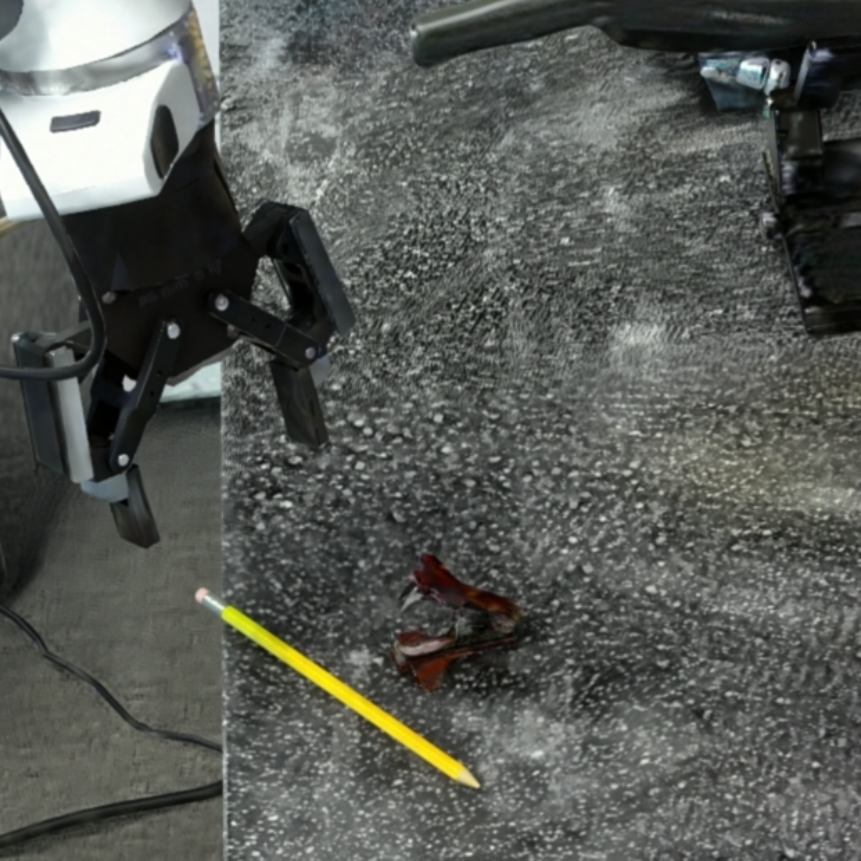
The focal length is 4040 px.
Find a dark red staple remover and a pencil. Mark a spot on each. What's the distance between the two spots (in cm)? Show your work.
Dark red staple remover: pixel (483, 617), depth ≈ 175.2 cm
Pencil: pixel (226, 613), depth ≈ 179.8 cm
Difference across the image ≈ 11.1 cm
Depth difference = 179.8 - 175.2 = 4.6 cm
Total distance = √(difference across the image² + depth difference²) = √(11.1² + 4.6²) = 12.0 cm
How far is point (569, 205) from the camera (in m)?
2.041
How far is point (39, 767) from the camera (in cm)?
306.5
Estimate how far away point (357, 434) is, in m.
1.905
